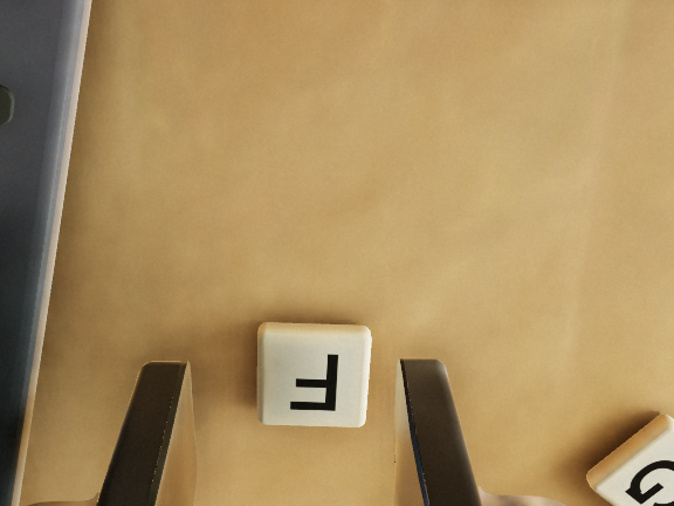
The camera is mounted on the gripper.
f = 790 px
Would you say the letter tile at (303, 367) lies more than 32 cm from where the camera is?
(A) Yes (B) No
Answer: (B) No
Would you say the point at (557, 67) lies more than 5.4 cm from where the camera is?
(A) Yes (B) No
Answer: (A) Yes
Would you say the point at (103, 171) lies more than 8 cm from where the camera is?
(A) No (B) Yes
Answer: (B) Yes
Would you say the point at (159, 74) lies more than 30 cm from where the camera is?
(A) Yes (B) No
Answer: (B) No
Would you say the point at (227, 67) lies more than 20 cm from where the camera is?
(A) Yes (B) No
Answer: (B) No
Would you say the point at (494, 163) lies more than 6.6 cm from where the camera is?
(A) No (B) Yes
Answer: (B) Yes
